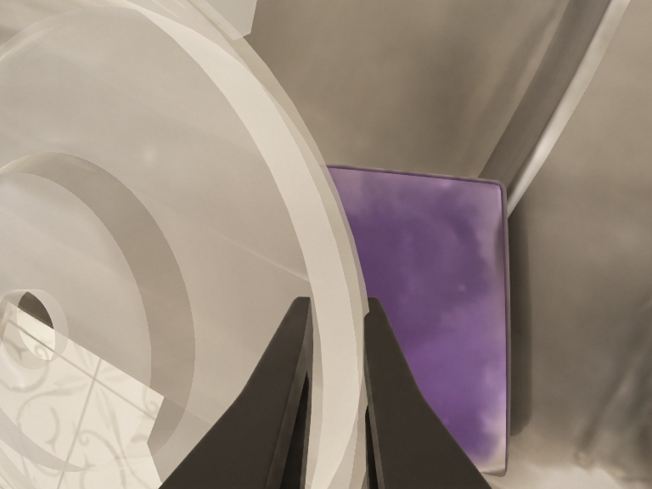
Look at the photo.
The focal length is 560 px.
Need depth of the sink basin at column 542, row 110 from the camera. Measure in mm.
Maybe 253mm.
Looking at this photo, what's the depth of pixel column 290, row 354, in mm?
The depth is 96mm.
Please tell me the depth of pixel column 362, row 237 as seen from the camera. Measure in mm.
Its depth is about 224mm.
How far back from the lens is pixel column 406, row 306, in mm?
Around 221mm.
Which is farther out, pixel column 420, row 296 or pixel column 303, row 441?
I'd go with pixel column 420, row 296.
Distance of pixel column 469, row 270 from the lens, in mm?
209mm, roughly.
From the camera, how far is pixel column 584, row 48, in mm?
212mm from the camera.
